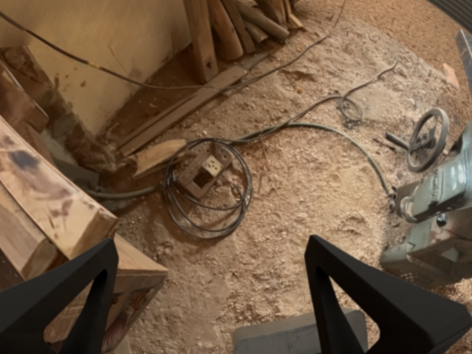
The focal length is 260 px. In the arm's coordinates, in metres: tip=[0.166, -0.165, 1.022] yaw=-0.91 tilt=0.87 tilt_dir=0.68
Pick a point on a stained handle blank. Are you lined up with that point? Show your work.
Stained handle blank: at (62, 212)
Spot straight below the gripper: (217, 268)
Gap right in the picture ≈ -0.125 m
Gap up in the picture ≈ 0.027 m
Picture right, in the arm's axes = (cos(yaw), sin(yaw)) = (cos(-0.91), sin(-0.91)) = (0.614, -0.790)
Picture up, in the arm's axes = (-sin(yaw), cos(yaw)) = (0.790, 0.614)
Move = gap right * picture right + gap up * picture up = -0.125 * (0.614, -0.790) + 0.027 * (0.790, 0.614) = (-0.055, 0.115) m
Target = tip + move = (0.166, -0.165) + (-0.055, 0.115) = (0.111, -0.050) m
Distance to move = sqrt((-0.055)^2 + 0.115^2) = 0.127 m
Lined up (within 0.02 m)? 0.127 >= 0.02, so no
